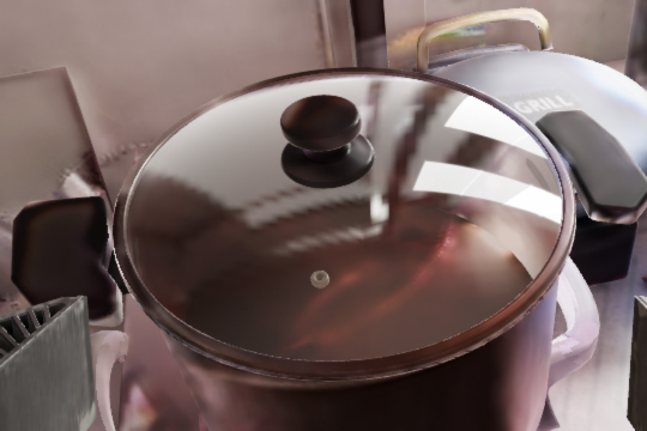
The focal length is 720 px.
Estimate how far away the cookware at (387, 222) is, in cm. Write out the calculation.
Actual size ≈ 27.0 cm
Endpoints: (112, 222), (574, 222)
Apparent size = 574 - 112 = 462 px
Depth = focal length · actual size / apparent size = 720 · 27.0 / 462 = 42.1 cm
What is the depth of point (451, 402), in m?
0.384
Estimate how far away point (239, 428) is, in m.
0.422
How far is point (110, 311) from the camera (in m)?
0.389
